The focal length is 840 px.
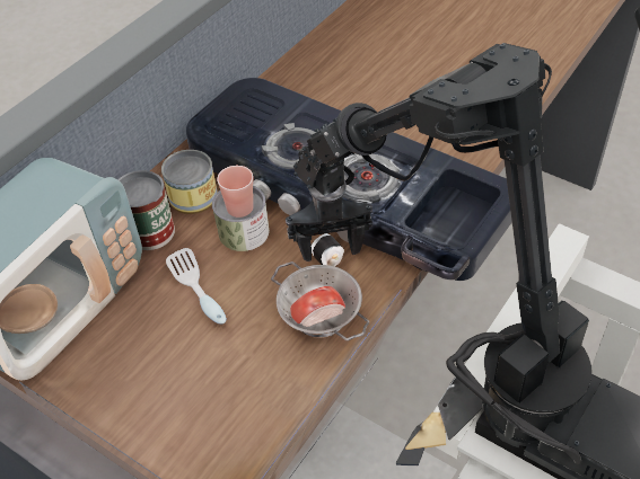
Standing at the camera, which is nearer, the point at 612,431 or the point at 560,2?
the point at 612,431

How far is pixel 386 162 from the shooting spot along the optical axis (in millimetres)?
1071

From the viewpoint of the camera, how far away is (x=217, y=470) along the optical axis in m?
0.852

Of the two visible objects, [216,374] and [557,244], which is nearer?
[216,374]

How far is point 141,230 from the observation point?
40.44 inches

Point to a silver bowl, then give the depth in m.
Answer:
(327, 326), 0.954 m

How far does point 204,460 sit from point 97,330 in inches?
8.55

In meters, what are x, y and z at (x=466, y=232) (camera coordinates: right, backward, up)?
(0.182, -1.039, 0.008)

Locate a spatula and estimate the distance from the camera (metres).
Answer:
(193,281), 1.015 metres

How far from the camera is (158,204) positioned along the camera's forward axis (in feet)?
3.318

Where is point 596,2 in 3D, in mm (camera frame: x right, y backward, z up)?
(456, -1381, 391)

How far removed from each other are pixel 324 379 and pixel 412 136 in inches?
16.28

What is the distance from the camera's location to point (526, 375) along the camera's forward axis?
728mm

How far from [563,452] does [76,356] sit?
1.759 feet

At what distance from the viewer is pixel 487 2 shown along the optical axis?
4.568 feet

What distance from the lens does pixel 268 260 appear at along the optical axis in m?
1.036

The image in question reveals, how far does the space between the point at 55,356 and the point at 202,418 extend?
0.632ft

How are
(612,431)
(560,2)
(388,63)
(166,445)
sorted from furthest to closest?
(560,2) > (388,63) > (166,445) > (612,431)

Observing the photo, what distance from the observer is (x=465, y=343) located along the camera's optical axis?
0.798 m

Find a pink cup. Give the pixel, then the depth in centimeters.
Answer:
(238, 177), 102.2 centimeters
